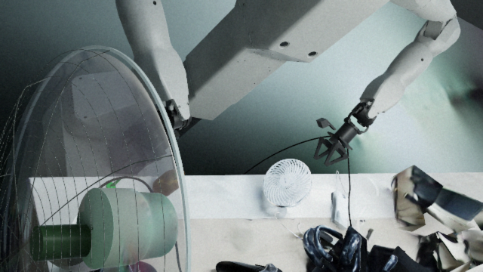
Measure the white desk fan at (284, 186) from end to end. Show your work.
Real span ≈ 21.9 cm
Edge pixels: (263, 208), (306, 165)
Apparent span = sqrt((306 - 263)^2 + (208 - 165)^2) = 61 px
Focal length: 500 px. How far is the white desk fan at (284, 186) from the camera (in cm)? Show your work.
Depth = focal length * real span / apparent span = 500 * 21.9 / 61 = 179.5 cm
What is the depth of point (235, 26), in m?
1.508
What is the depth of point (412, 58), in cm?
171.0
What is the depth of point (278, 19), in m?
1.375
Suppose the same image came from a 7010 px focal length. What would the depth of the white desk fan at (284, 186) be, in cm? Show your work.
Depth = focal length * real span / apparent span = 7010 * 21.9 / 61 = 2516.7 cm
